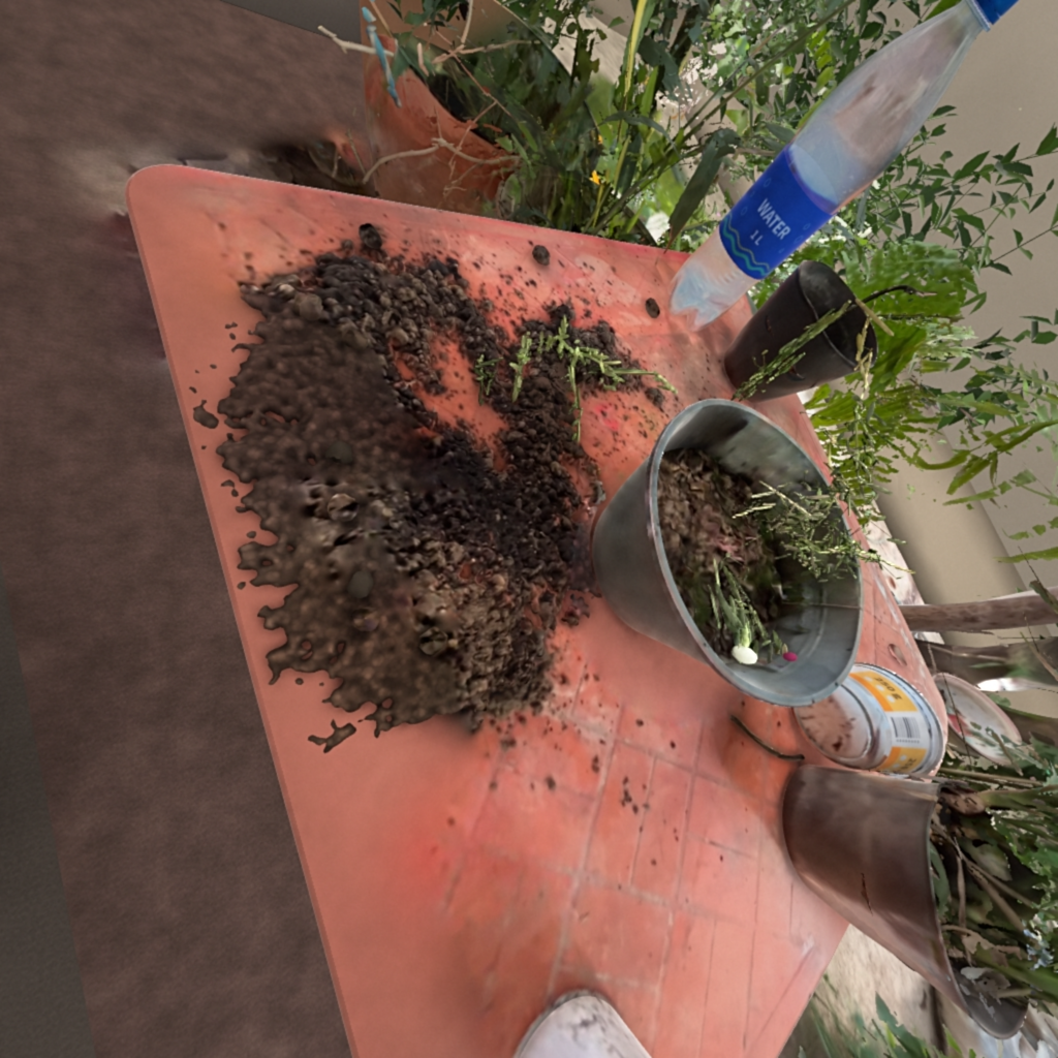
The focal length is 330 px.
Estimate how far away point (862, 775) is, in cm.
31.1
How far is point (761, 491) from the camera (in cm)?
32.3
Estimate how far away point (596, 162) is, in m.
0.867
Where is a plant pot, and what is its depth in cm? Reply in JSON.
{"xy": [982, 898], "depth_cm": 28.5}
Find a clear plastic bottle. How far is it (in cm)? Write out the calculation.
Position in the image: (818, 155)
Edge pixels: (797, 133), (861, 192)
Apparent span = sqrt((861 - 797)^2 + (192 - 133)^2) = 87 px
Actual span: about 8.3 cm
Depth = focal length * actual span / apparent span = 330 * 8.3 / 87 = 31.5 cm
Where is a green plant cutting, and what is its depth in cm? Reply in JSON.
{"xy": [610, 373], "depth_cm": 35.7}
